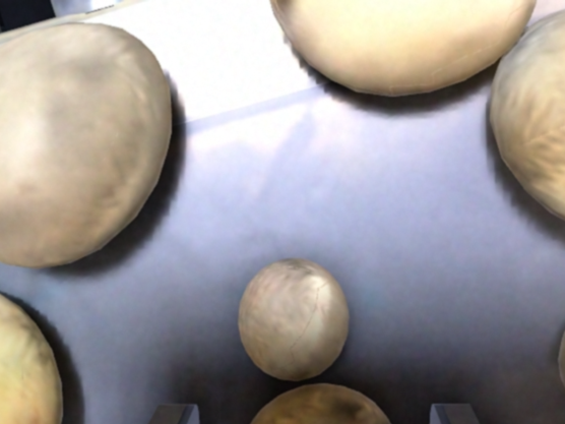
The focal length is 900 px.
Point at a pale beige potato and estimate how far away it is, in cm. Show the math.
Location: (64, 104)
Edges: (10, 40), (97, 249)
Apparent size = sqrt((97 - 10)^2 + (249 - 40)^2) = 226 px
Physical size ≈ 3.5 cm
Distance from the camera = focal length * physical size / apparent size = 900 * 3.5 / 226 = 13.9 cm
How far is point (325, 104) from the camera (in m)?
0.165
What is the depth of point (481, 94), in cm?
16.5
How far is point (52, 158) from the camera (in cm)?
13.6
